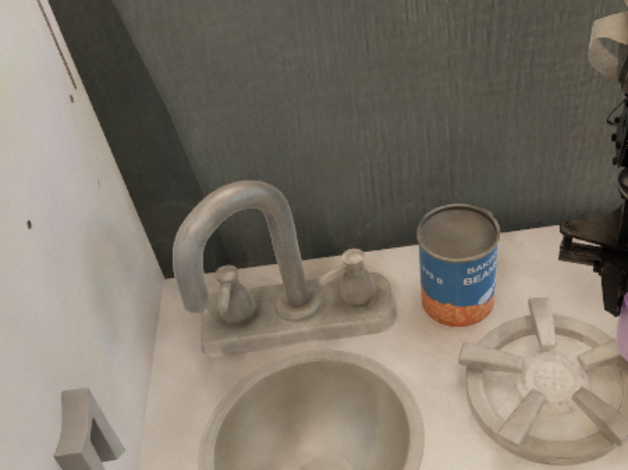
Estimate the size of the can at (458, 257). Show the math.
Actual span ~ 10.0 cm
Edges: (458, 204), (458, 326)
Span in the image = 326 - 204 = 122 px
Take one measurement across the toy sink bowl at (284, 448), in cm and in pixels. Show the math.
Actual span ~ 16.2 cm
Edges: (203, 434), (424, 434)
Span in the image = 424 - 203 = 221 px
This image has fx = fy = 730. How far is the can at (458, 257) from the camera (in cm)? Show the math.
Depth = focal length * actual span / span in the image = 730 * 10.0 / 122 = 59.8 cm
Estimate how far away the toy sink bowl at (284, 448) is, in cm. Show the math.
Depth = focal length * actual span / span in the image = 730 * 16.2 / 221 = 53.5 cm
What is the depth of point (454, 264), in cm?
54.4
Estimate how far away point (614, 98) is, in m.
0.648
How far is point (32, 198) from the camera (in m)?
0.403
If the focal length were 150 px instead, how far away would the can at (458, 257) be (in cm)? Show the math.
Depth = focal length * actual span / span in the image = 150 * 10.0 / 122 = 12.3 cm
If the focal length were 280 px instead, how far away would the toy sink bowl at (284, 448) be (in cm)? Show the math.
Depth = focal length * actual span / span in the image = 280 * 16.2 / 221 = 20.5 cm
